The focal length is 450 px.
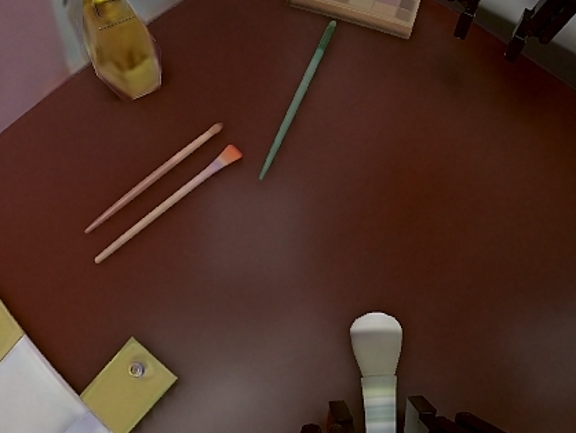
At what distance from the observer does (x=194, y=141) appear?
0.270 metres

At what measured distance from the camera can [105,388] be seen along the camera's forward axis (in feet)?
0.658

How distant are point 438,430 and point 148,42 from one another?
0.854 ft

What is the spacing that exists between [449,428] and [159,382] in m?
0.132

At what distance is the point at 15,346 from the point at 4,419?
0.135ft

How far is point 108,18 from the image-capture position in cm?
23.2

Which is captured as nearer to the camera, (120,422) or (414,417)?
(414,417)

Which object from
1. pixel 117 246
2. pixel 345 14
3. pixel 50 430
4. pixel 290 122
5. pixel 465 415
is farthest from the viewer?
pixel 345 14

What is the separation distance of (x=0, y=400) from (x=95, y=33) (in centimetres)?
21.5

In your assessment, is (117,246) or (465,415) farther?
(117,246)

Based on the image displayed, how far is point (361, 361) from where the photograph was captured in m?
0.210

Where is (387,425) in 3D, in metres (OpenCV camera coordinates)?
(0.046, 0.098, 0.192)

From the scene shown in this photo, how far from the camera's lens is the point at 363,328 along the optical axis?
0.709 ft

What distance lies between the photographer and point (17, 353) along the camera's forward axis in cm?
20.5

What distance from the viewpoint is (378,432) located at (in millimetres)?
191

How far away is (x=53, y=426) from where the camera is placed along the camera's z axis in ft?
0.624

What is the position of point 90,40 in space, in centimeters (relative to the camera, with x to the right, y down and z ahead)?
(-12.6, -11.0, 25.3)
